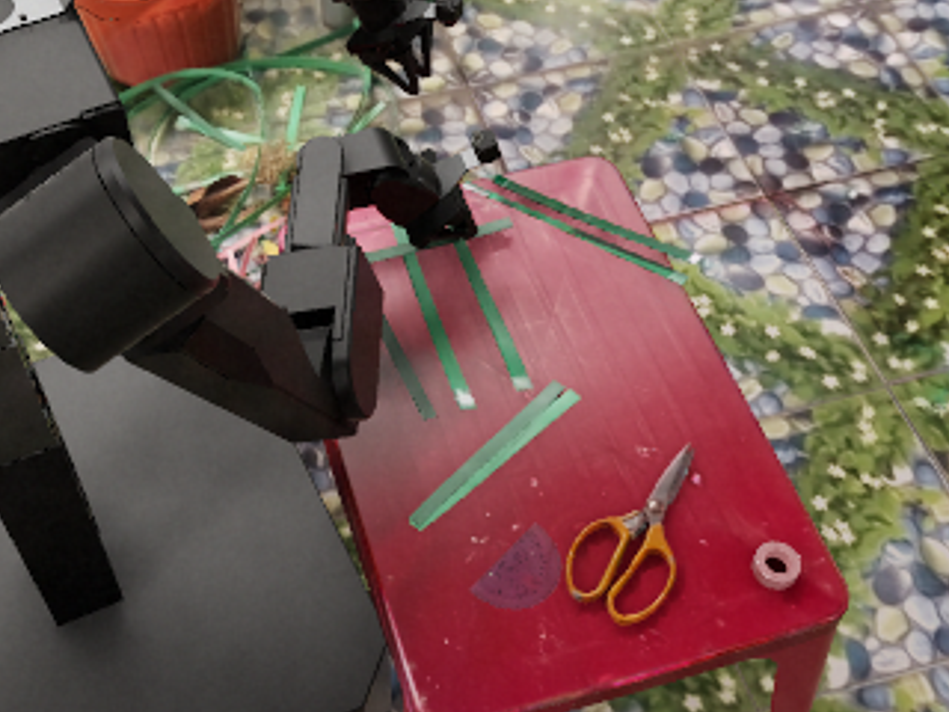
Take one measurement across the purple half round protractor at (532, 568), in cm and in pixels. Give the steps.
Actual size ≈ 8.6 cm
Edge pixels: (495, 606), (556, 545)
Size in pixels = √((556 - 495)² + (606 - 545)²) = 86 px
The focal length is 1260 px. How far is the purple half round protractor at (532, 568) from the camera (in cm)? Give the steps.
Distance = focal length · actual size / size in pixels = 1260 · 8.6 / 86 = 126.0 cm
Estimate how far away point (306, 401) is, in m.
1.046
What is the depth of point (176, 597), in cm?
146.8
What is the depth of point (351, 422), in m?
1.147
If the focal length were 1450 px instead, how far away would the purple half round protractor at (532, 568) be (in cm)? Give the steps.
Distance = focal length · actual size / size in pixels = 1450 · 8.6 / 86 = 145.0 cm
